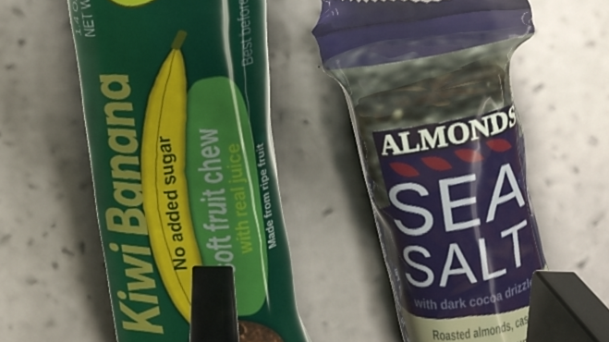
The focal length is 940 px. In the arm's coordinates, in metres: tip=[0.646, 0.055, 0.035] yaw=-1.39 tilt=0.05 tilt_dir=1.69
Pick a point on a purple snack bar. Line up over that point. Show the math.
Purple snack bar: pixel (456, 273)
Where the gripper would land: (345, 204)
Offset right in the picture ≈ 0.022 m
Offset up in the picture ≈ -0.008 m
Picture right, in the arm's axes = (cos(yaw), sin(yaw)) = (cos(-1.39), sin(-1.39)) = (0.180, -0.984)
Picture up, in the arm's axes = (-sin(yaw), cos(yaw)) = (0.984, 0.180)
Move = offset right · picture right + offset up · picture up = 0.022 · (0.180, -0.984) + (-0.008) · (0.984, 0.180) = (-0.004, -0.023) m
New position = tip + move = (0.646, 0.055) + (-0.004, -0.023) = (0.642, 0.032) m
Length of the move = √((-0.004)² + (-0.023)²) = 0.023 m
Lined up already (within 0.02 m)? 0.023 ≥ 0.02, so no
